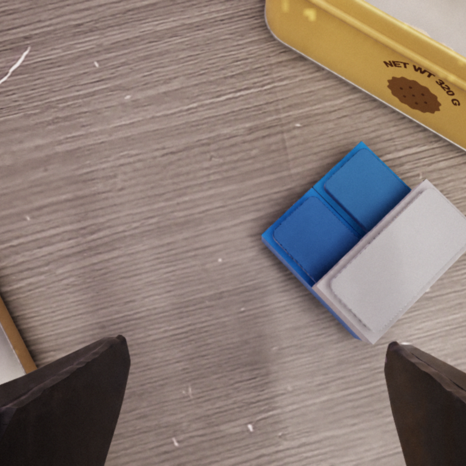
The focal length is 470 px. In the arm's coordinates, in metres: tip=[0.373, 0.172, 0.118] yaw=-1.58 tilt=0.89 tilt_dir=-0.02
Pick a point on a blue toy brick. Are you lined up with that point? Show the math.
Blue toy brick: pixel (363, 207)
Where the gripper would land if it went straight down: (260, 321)
Gap right in the picture ≈ 0.045 m
Gap up in the picture ≈ 0.049 m
Picture right, in the arm's axes = (cos(yaw), sin(yaw)) = (cos(-1.58), sin(-1.58)) = (-0.009, -1.000)
Picture up, in the arm's axes = (-sin(yaw), cos(yaw)) = (1.000, -0.009)
Move = gap right × picture right + gap up × picture up = 0.045 × (-0.009, -1.000) + 0.049 × (1.000, -0.009) = (0.049, -0.045) m
Target = tip + move = (0.373, 0.172) + (0.049, -0.045) = (0.422, 0.127) m
Distance to move = √(0.049² + (-0.045)²) = 0.067 m
Lined up (within 0.02 m)? 0.067 ≥ 0.02, so no
